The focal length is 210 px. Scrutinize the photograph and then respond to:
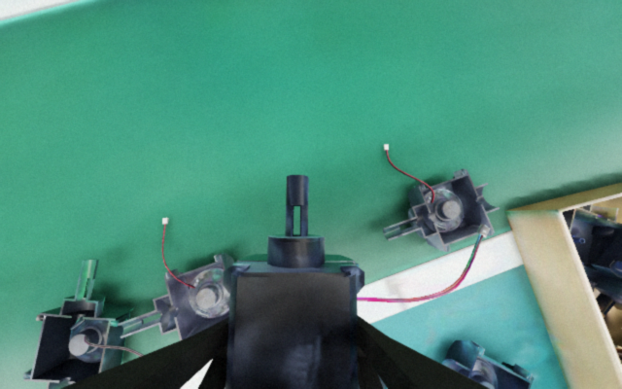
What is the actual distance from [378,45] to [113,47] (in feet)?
1.075

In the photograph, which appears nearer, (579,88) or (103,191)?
(103,191)

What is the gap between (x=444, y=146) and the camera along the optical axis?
0.828 ft

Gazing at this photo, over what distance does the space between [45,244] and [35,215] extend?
0.114ft

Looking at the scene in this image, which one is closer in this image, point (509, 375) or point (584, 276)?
point (584, 276)

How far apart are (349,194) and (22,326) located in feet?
1.199

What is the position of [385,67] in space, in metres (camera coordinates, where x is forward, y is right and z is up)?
(0.264, 0.093, 0.159)

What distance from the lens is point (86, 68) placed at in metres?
0.254

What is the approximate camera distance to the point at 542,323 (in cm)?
22.9

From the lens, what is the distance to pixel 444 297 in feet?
0.754

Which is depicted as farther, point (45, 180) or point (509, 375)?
point (45, 180)

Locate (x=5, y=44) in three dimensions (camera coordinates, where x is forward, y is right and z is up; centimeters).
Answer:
(25.5, -36.9, 18.1)

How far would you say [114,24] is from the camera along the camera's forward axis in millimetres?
262

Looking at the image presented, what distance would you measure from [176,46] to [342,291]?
33.3cm

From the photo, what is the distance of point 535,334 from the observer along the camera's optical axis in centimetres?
22.7

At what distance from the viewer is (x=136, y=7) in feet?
0.873

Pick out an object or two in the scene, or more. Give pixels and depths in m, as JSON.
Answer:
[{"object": "open black housing", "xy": [483, 229], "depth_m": 0.134}, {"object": "black speaker housing", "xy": [189, 298], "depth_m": 0.215}]

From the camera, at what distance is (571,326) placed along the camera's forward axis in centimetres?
20.3
